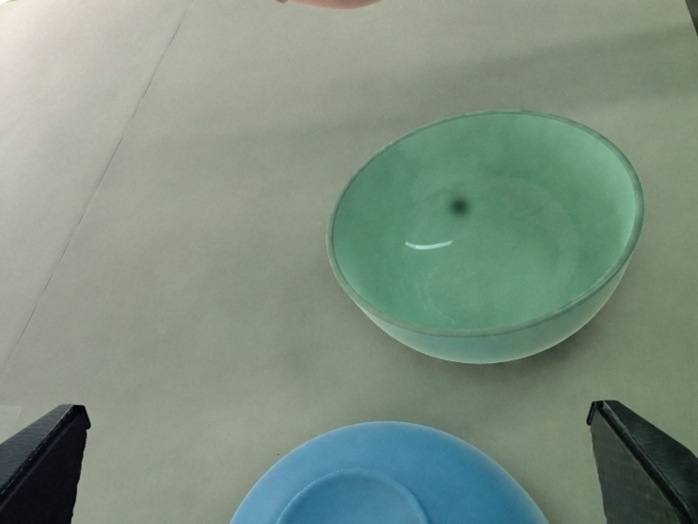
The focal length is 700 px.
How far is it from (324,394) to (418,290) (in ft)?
0.22

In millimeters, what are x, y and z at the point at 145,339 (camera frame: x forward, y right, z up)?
(383, -111, -42)

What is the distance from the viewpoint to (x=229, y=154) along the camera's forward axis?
1.565ft

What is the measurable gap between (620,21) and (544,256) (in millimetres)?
210

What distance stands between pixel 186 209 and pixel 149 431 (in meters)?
0.16

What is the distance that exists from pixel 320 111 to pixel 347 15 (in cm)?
12.1

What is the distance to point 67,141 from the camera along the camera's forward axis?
546 millimetres

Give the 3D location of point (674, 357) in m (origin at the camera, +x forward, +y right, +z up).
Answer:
(0.294, 0.136, -0.040)

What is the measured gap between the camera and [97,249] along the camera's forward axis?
1.466ft

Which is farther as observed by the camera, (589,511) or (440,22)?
(440,22)

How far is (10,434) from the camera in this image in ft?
1.20

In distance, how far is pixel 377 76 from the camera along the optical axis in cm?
49.0

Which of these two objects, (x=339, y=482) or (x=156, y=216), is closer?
(x=339, y=482)

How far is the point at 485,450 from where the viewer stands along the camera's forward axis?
0.29m

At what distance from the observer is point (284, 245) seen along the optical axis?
40.3cm

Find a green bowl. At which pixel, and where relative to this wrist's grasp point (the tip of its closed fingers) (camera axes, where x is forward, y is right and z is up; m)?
[551, 214], offset (0.233, 0.099, 0.047)

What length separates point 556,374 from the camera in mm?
304

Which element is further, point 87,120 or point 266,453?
point 87,120
